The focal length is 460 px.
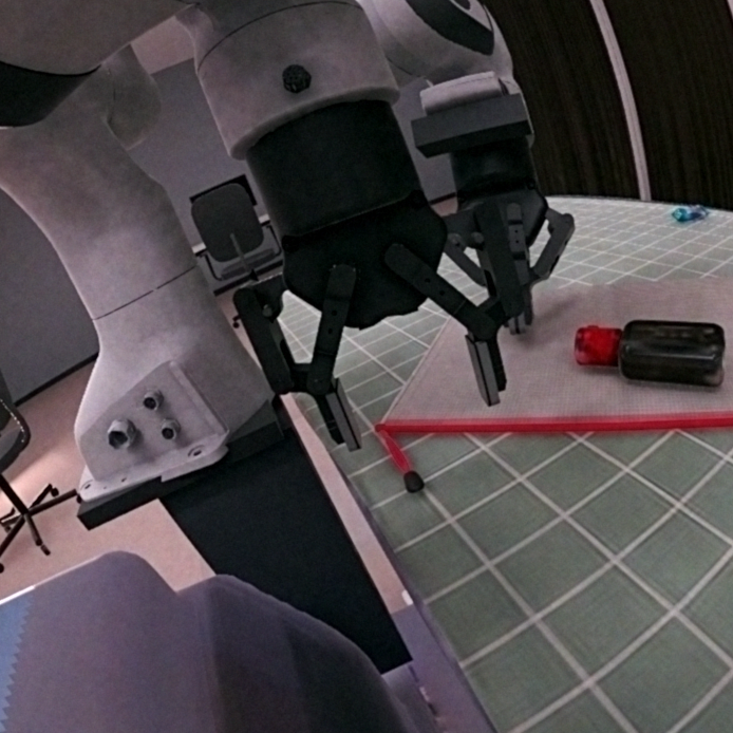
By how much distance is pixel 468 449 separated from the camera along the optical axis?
284 millimetres

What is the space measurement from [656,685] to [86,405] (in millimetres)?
437

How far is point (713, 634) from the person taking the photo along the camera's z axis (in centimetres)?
12.3

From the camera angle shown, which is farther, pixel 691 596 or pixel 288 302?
pixel 288 302

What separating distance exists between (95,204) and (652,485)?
0.408m

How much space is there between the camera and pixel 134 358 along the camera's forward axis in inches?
13.41

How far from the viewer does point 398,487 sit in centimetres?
27.4

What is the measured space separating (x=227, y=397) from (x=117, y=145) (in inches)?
8.97

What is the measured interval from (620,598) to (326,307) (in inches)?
7.39

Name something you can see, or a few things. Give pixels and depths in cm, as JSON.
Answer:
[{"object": "black bottle", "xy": [671, 349], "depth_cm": 24.7}]

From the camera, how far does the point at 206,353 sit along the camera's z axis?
0.364 meters

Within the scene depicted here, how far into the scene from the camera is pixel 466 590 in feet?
0.629

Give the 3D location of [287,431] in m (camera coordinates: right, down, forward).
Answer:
(-0.068, 0.056, 0.390)

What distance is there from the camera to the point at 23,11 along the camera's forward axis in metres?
0.084

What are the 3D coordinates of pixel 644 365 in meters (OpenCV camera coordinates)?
(0.180, -0.003, 0.260)

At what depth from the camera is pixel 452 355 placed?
1.307 ft

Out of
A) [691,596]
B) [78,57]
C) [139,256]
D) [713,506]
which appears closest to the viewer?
[78,57]

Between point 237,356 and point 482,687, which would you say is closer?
point 482,687
